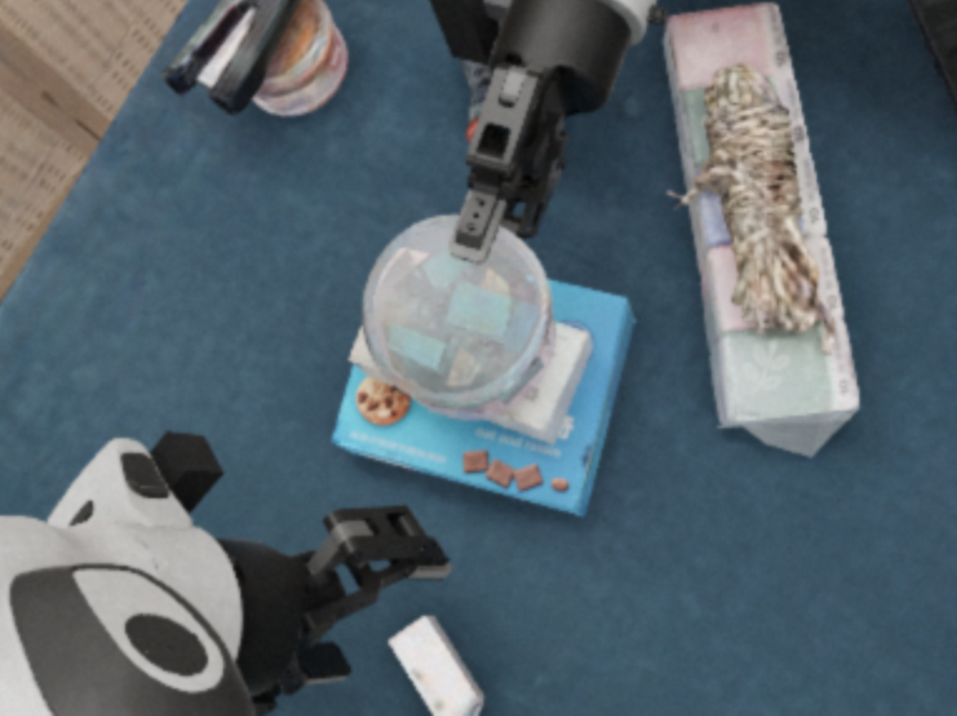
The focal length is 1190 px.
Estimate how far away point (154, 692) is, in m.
0.393
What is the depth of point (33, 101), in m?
1.576
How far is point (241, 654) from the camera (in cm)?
53.8
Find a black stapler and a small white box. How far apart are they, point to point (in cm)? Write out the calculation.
Black stapler: pixel (244, 36), depth ≈ 84.0 cm
Small white box: pixel (432, 667), depth ≈ 74.0 cm
Difference in the image plane ≈ 43.0 cm
Depth difference = 84.0 − 74.0 = 10.0 cm
Straight-line distance = √(difference in the image plane² + depth difference²) = √(43.0² + 10.0²) = 44.1 cm
